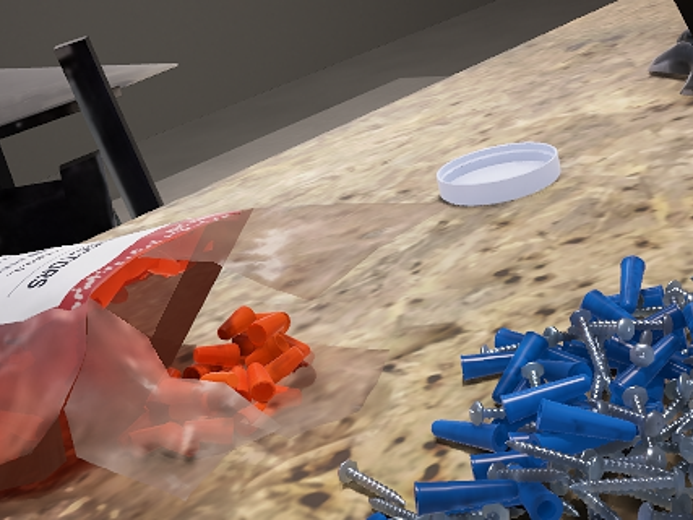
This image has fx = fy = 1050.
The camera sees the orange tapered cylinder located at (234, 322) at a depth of 42.5cm.
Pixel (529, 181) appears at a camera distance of 55.8cm.
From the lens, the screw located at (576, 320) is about 36.0cm away.
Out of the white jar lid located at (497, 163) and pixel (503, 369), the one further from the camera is the white jar lid located at (497, 163).
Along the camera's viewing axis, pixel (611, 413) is 31.1cm out.
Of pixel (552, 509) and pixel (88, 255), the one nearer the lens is pixel (552, 509).
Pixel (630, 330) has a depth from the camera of 34.4cm.
